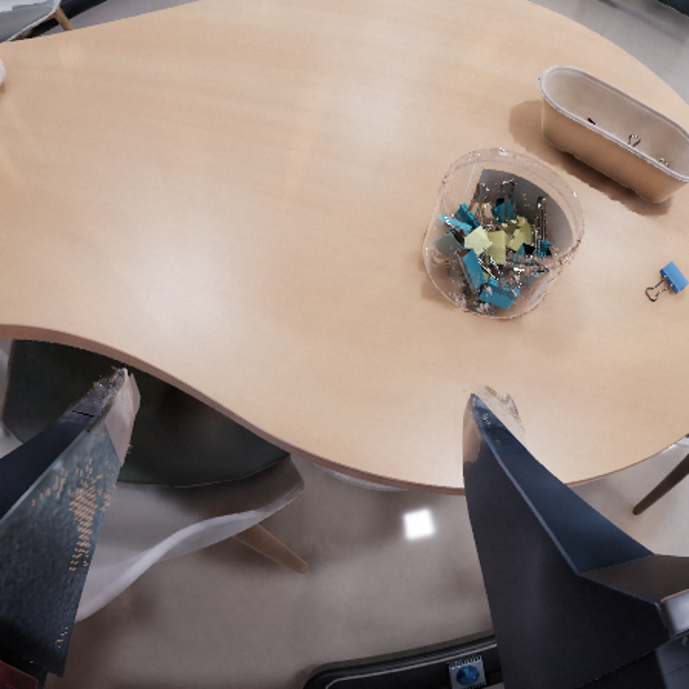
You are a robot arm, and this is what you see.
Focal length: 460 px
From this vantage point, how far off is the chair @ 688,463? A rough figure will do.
Around 75 centimetres.
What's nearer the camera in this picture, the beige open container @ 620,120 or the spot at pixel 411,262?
The closer one is the spot at pixel 411,262.
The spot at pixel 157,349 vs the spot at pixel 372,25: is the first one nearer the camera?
Yes
